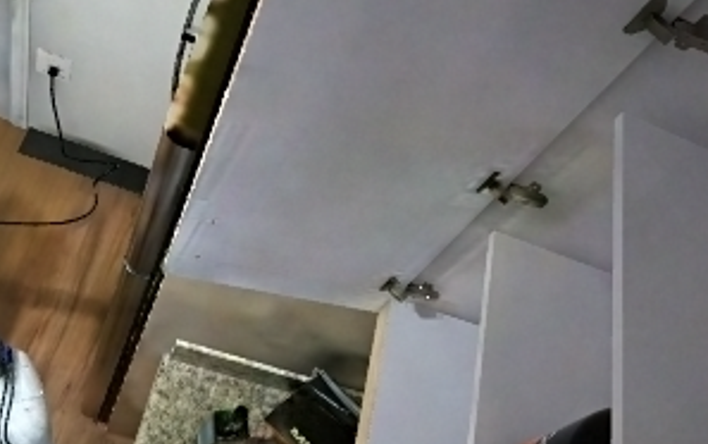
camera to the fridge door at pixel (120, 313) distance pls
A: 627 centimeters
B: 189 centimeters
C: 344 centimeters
B
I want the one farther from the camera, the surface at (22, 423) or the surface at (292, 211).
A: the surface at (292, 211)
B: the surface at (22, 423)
B
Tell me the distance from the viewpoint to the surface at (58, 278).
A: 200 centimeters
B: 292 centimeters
B
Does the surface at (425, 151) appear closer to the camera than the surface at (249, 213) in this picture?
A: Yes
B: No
A
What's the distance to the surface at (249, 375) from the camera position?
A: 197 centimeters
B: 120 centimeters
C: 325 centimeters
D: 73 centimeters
A
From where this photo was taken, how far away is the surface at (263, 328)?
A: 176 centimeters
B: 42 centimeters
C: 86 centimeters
A
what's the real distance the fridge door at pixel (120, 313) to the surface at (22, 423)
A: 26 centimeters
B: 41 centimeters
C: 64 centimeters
B
